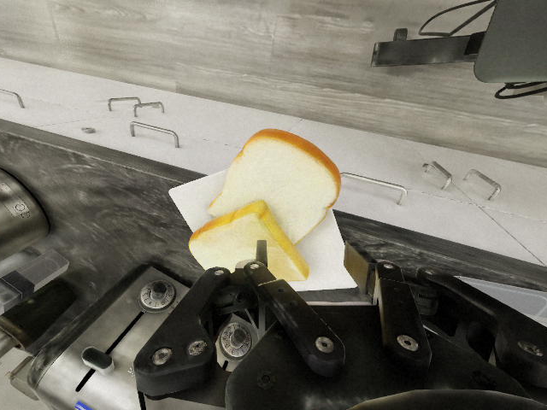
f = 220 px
Measured from the camera, the cupboard door at pixel (98,99) is 0.64 meters away.
The scene depth at pixel (532,371) is 0.07 meters.
Of pixel (110,402) and pixel (150,216), the one nearer the lens is pixel (110,402).
The distance from the camera to pixel (536,109) comes out to 0.81 meters.
Of pixel (243,344) and pixel (353,49), the shallower in depth is pixel (243,344).
Relative to the camera, pixel (522,258) sits at a depth of 0.28 meters.
